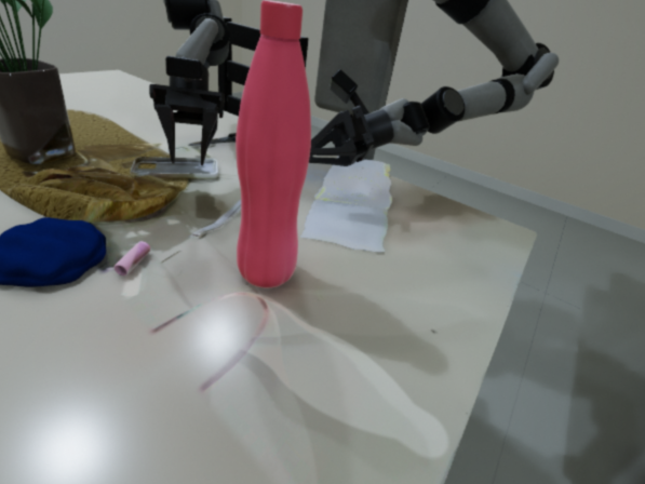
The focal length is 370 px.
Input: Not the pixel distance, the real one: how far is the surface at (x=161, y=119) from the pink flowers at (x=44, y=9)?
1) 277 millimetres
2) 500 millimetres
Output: 1
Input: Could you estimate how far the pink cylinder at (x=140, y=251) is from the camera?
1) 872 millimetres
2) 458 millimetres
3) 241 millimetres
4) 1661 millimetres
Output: 2
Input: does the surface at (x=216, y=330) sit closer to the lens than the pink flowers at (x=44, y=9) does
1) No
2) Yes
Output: 2
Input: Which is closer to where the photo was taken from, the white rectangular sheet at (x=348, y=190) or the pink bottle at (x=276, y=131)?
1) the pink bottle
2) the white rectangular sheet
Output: 1
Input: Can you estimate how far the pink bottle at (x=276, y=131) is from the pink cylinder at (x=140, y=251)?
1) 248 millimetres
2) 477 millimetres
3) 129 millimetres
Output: 1
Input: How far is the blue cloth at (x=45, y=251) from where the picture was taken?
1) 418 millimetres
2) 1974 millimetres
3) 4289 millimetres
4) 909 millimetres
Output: 1
